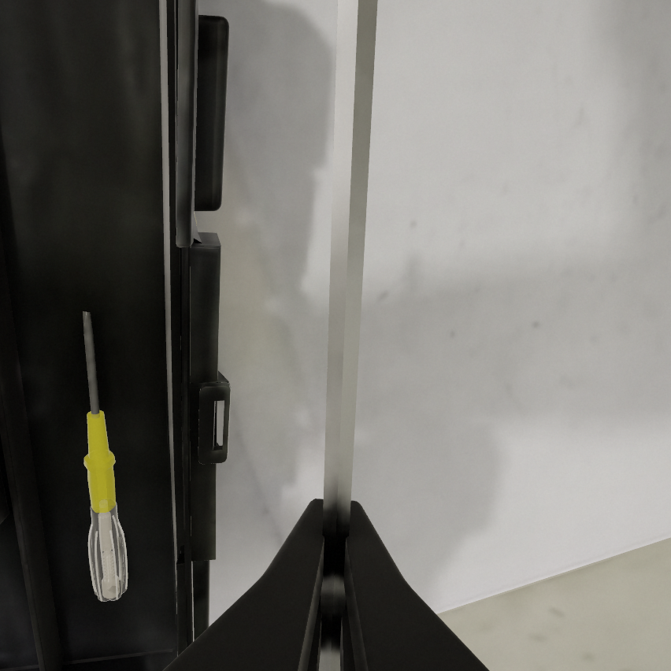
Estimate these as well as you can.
- Tell me the distance from the viewpoint to the black toolbox at (x=208, y=134). Report lengths in centimeters.
- 14.9 centimeters
- Tell me the distance from the viewpoint to the surface at (x=16, y=131). Report lengths in centimeters.
- 17.3 centimeters
- Tell me the distance from the viewpoint to the surface at (x=137, y=584). Report lengths in centimeters.
- 26.5 centimeters
- Tell me the distance from the viewpoint to the surface at (x=35, y=498). Report lengths in centimeters.
- 23.0 centimeters
- Tell me the distance from the viewpoint to the surface at (x=212, y=286). Report lengths in centimeters.
- 15.9 centimeters
- Tell me the distance from the viewpoint to the surface at (x=177, y=136). Report lengths in centimeters.
- 13.6 centimeters
